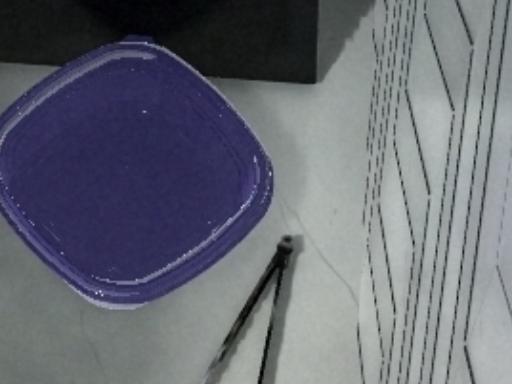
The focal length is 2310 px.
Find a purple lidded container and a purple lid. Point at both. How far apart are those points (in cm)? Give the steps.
Purple lidded container: at (119, 54), depth ≈ 161.1 cm
Purple lid: at (153, 127), depth ≈ 158.6 cm
Gap across the image ≈ 5.6 cm
Depth gap = 161.1 − 158.6 = 2.5 cm
Distance = √(gap across the image² + depth gap²) = √(5.6² + 2.5²) = 6.1 cm
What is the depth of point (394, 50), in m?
1.498
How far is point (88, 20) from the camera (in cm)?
161.3
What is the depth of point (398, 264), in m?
1.326
